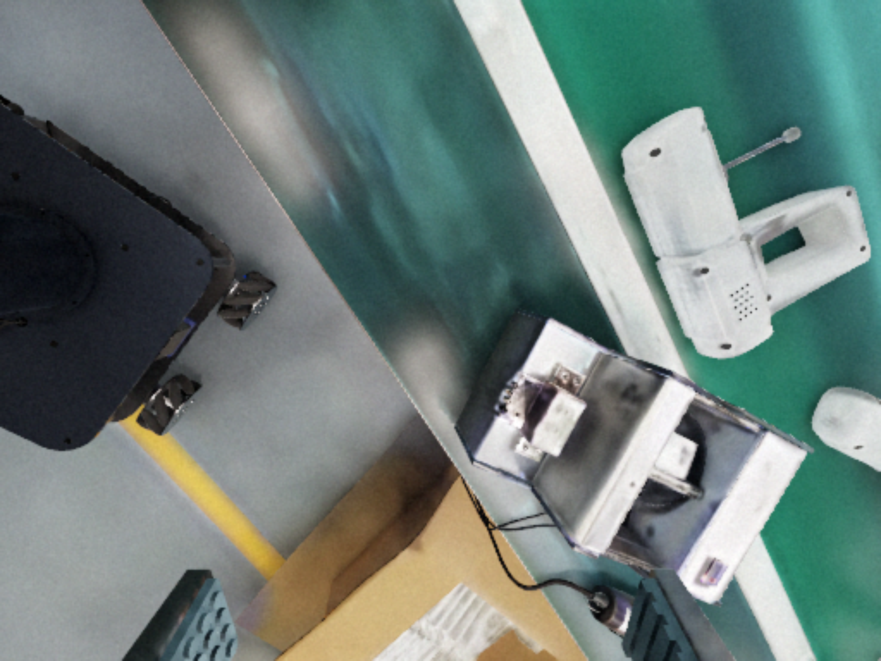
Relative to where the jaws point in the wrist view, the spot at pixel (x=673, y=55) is 0.186 m up.
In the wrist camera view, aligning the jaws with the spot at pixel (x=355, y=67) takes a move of 0.064 m left and 0.164 m up.
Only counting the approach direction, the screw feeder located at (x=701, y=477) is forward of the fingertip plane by 0.141 m.
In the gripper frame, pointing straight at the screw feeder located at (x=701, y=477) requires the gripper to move down.
